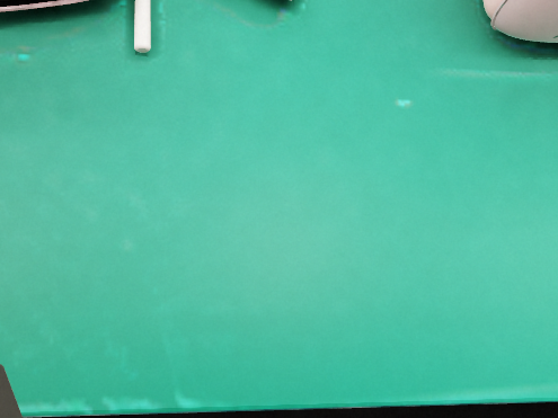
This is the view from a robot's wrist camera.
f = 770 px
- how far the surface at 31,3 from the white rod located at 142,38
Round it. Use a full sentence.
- A straight line from the surface at 31,3 to the white rod located at 142,38 would be 6cm long.
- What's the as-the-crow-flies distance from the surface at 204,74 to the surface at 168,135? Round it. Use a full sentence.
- The vector from the surface at 204,74 to the surface at 168,135 has a length of 4cm.
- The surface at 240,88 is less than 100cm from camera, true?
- Yes.
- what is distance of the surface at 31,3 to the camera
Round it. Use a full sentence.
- From where the picture was taken, the surface at 31,3 is about 43cm away.
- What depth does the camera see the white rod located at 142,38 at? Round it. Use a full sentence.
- The distance from the camera to the white rod located at 142,38 is 43cm.
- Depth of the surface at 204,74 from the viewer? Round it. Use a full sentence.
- In this image, the depth of the surface at 204,74 is roughly 44cm.
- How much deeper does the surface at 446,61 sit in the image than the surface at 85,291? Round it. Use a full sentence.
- The surface at 446,61 sits deeper in the scene than the surface at 85,291, by 6cm.
